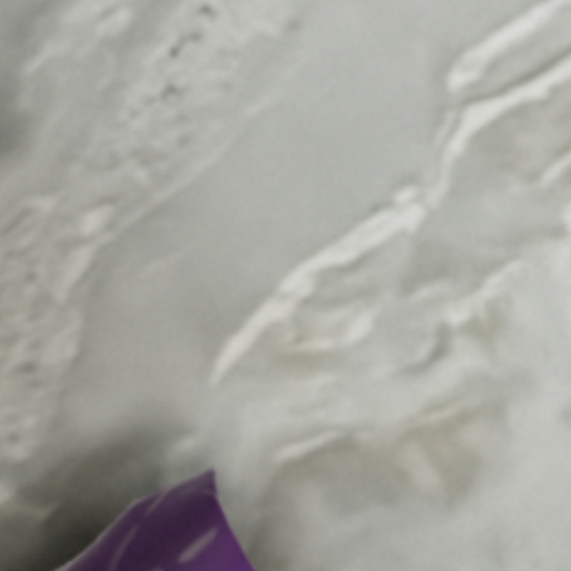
distance from camera to the point at (305, 183) - 216 mm
the point at (13, 228) camera depth - 216 mm
camera depth of the point at (108, 420) - 211 mm
the point at (297, 285) depth - 213 mm
the point at (297, 285) ↔ the point at (509, 138) distance - 39 mm
the point at (509, 138) camera distance - 215 mm
the point at (544, 73) depth estimate - 217 mm
